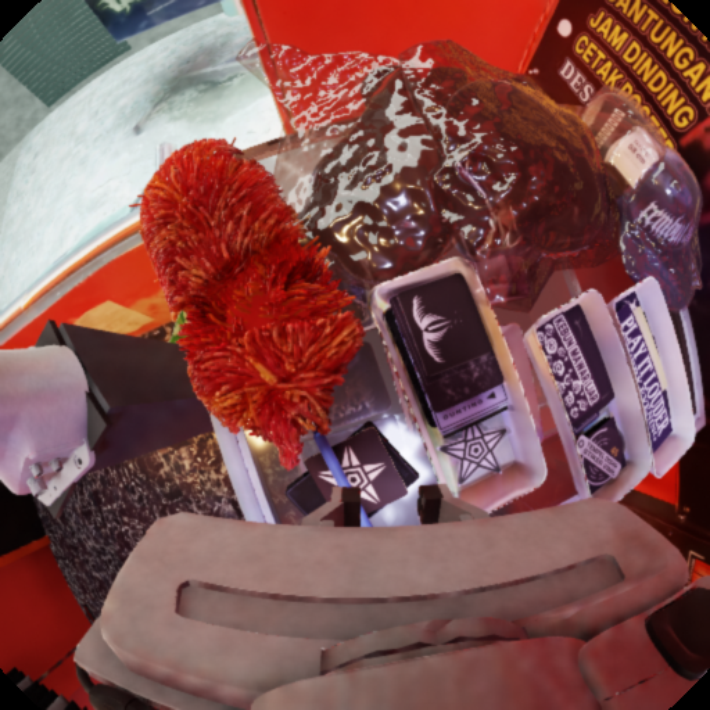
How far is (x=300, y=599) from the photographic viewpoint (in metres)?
0.076

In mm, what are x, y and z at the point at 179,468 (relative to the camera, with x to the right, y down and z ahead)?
(-786, 506, 1257)

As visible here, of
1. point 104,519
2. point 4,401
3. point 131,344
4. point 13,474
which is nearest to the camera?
point 4,401

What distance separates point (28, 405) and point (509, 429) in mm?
446

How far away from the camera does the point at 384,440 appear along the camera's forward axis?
25.8 cm

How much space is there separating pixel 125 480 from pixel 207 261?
1633 mm

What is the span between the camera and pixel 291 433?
22.5 centimetres

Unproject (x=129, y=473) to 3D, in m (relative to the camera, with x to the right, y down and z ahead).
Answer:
(-1.105, 0.581, 1.262)

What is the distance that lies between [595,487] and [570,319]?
6.63 inches

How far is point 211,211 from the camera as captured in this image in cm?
20.4

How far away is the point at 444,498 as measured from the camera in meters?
0.144

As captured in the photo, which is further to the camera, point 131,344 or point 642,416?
point 131,344

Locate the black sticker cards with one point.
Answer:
(443, 407)

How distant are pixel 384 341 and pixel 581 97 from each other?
606 millimetres

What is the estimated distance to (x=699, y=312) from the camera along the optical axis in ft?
0.962

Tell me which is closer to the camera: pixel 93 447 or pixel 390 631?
pixel 390 631

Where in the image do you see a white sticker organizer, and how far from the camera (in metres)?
(599, 319), 0.238 metres

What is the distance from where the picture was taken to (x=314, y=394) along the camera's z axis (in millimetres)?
220

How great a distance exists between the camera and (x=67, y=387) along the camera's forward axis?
0.814ft
